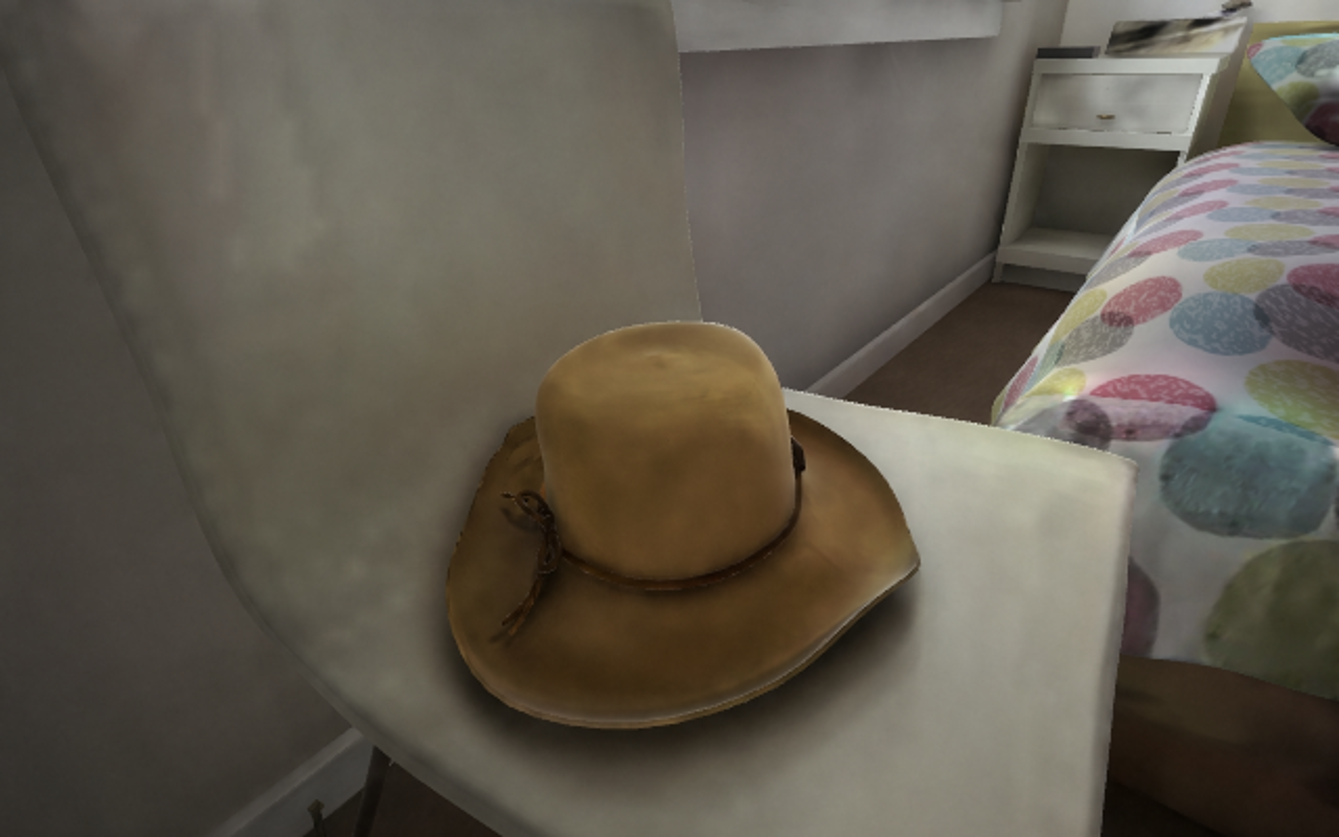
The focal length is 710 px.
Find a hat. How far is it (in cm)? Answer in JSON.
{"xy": [607, 595], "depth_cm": 37.4}
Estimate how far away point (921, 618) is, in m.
0.41
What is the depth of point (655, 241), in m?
0.64
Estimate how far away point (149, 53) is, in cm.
30.9
